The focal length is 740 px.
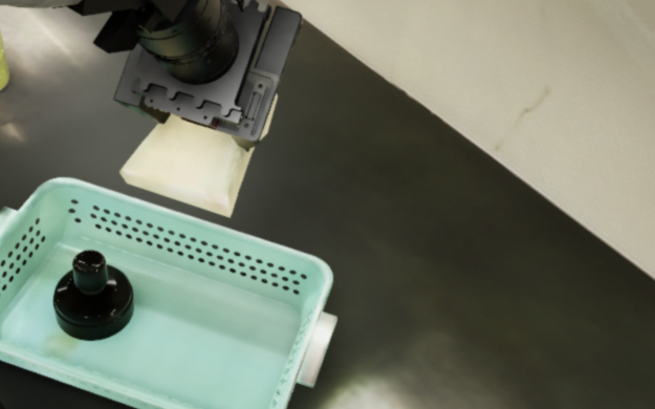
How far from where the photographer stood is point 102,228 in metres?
0.682

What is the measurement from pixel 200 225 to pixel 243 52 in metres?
0.200

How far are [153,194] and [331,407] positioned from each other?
0.950ft

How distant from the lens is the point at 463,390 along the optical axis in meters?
0.642

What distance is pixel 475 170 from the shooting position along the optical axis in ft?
2.793

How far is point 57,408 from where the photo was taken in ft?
1.890

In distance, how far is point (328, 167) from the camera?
2.683 ft

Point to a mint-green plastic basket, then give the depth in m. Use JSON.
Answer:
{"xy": [237, 342], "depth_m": 0.638}

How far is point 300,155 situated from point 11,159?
0.991ft

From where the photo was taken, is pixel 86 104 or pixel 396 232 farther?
pixel 86 104

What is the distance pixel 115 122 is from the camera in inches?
32.19

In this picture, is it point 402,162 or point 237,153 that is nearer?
point 237,153

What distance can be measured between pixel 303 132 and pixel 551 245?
11.97 inches

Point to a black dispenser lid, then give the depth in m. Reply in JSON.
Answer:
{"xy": [103, 305], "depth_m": 0.607}

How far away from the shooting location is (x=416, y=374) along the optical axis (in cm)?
64.6

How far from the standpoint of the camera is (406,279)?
28.38 inches

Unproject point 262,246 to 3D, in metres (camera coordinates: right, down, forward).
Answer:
(-0.057, 0.037, 0.647)

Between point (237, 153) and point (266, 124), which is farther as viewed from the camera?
point (266, 124)

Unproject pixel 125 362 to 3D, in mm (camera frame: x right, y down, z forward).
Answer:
(-167, 131, 609)
